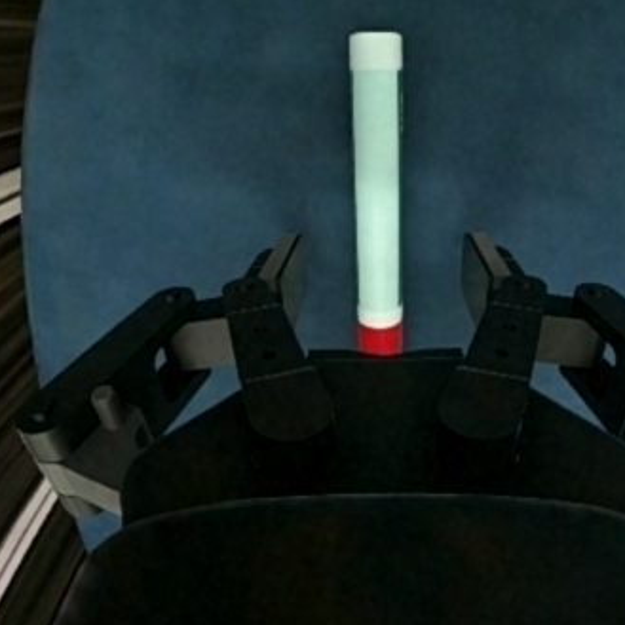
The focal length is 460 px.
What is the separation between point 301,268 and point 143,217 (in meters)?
0.077

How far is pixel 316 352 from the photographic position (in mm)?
92

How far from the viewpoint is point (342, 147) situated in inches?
6.07

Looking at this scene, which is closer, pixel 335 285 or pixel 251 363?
pixel 251 363

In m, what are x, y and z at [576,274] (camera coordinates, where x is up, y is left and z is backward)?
(0.013, -0.108, -0.166)

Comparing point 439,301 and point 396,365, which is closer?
point 396,365

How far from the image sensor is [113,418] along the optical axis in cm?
8.1

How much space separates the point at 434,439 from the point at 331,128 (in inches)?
4.74

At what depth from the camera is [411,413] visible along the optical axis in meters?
0.073

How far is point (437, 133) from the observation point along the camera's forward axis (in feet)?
0.481

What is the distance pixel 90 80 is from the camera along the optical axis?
153 millimetres

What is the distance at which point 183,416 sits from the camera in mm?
234

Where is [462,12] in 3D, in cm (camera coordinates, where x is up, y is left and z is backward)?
(10.0, -4.9, -12.4)

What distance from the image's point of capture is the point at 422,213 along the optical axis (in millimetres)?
162

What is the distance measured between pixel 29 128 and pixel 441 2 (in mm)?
179

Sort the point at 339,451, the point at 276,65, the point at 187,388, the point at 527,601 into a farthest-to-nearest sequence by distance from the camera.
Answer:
the point at 276,65
the point at 187,388
the point at 339,451
the point at 527,601

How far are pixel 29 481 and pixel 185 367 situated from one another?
3.099ft

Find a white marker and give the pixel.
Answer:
(378, 215)
